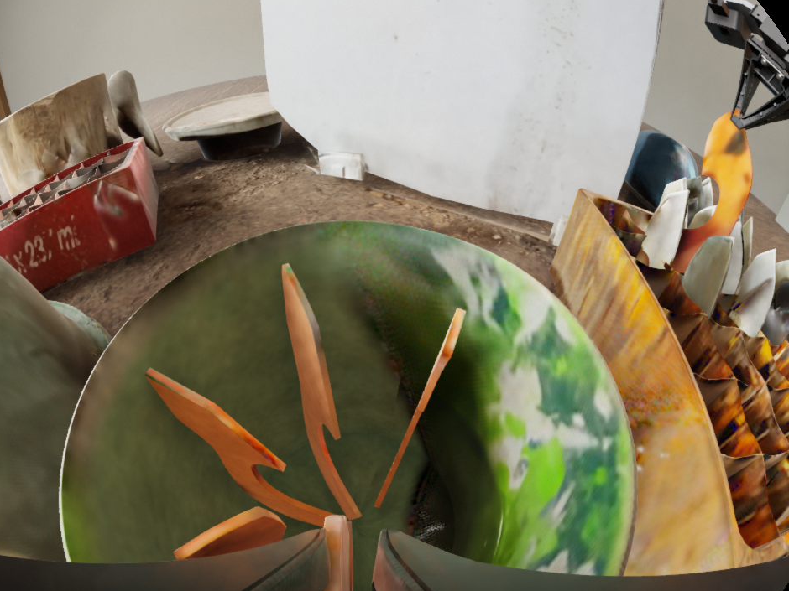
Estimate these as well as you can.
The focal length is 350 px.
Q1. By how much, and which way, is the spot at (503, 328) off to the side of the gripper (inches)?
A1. right: 2.2 inches

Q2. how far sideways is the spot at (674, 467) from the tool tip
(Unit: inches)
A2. right: 7.2 inches

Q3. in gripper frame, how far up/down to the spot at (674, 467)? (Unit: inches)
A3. down: 1.2 inches

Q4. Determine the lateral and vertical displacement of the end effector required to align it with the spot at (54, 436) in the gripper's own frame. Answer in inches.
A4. left: 7.8 inches / down: 0.8 inches

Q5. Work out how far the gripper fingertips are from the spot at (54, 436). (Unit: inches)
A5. roughly 8.8 inches

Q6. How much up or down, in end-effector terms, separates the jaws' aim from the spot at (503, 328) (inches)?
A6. up: 2.0 inches

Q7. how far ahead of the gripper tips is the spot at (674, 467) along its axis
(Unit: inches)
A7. roughly 2.9 inches

